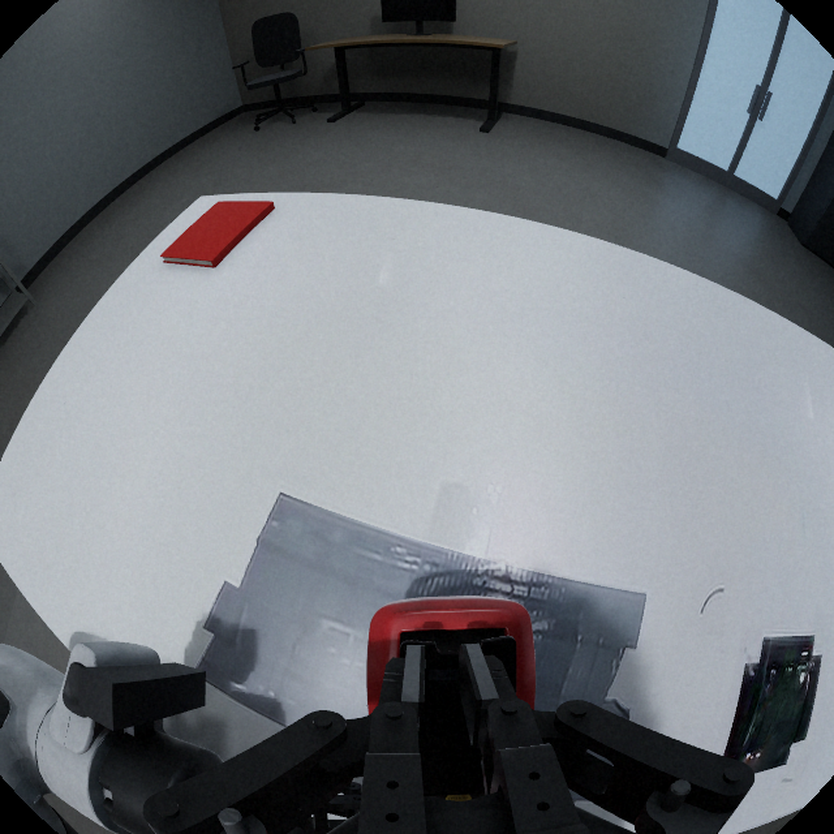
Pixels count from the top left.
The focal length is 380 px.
gripper-closest of the point at [206, 538] and the point at [125, 588]: The point at [206, 538]
the point at [50, 532] lateral displacement from the jaws: 40.5 cm left
the point at [50, 532] forward distance from tips along the gripper's pointing direction: 14.4 cm
